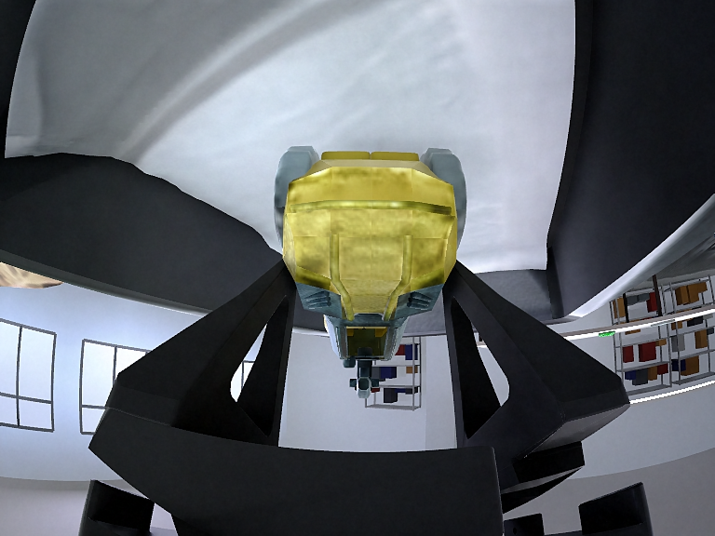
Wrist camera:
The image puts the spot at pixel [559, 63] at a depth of 94 millimetres.
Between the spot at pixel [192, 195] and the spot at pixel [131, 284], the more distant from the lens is the spot at pixel [192, 195].
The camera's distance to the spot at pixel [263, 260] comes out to 281 millimetres.
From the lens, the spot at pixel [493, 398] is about 90 millimetres away.
